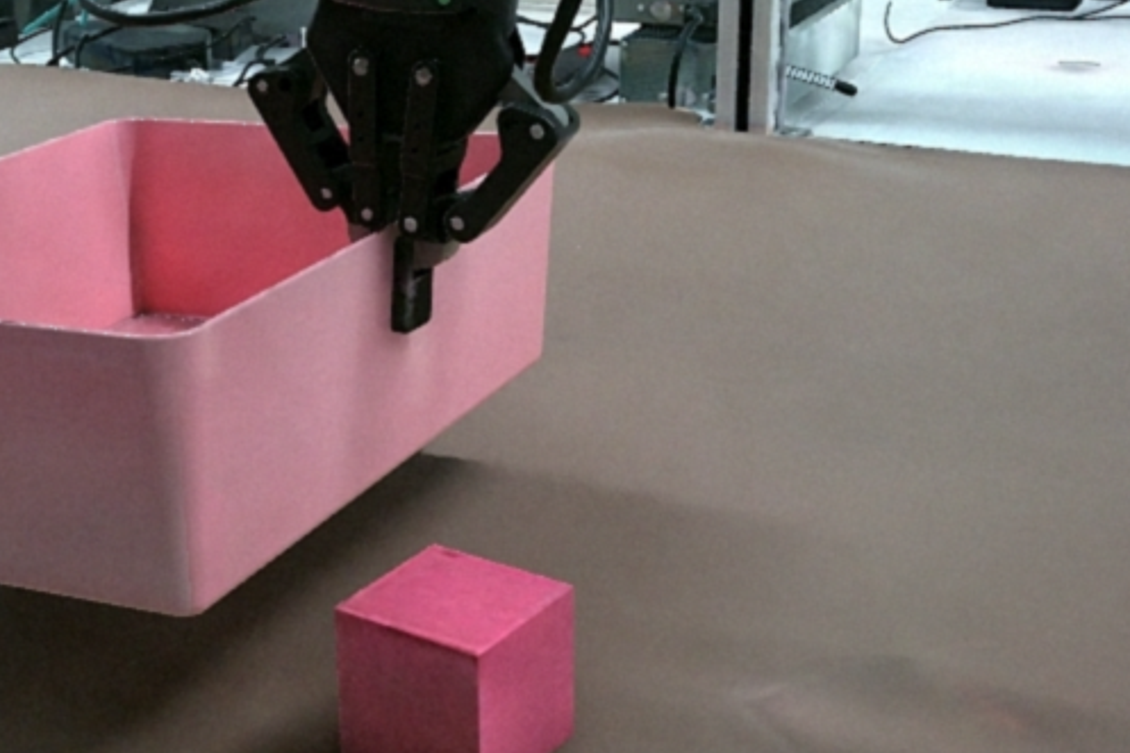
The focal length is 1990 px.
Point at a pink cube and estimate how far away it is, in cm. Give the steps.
Pixel: (487, 638)
Edge pixels: (337, 676), (572, 676)
Size in pixels = 572 - 337 = 235 px
Real size: about 8.3 cm
Distance from the camera = focal length * real size / size in pixels = 1990 * 8.3 / 235 = 70.3 cm
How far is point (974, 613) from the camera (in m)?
0.782
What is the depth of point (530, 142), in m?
0.706
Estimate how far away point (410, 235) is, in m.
0.742
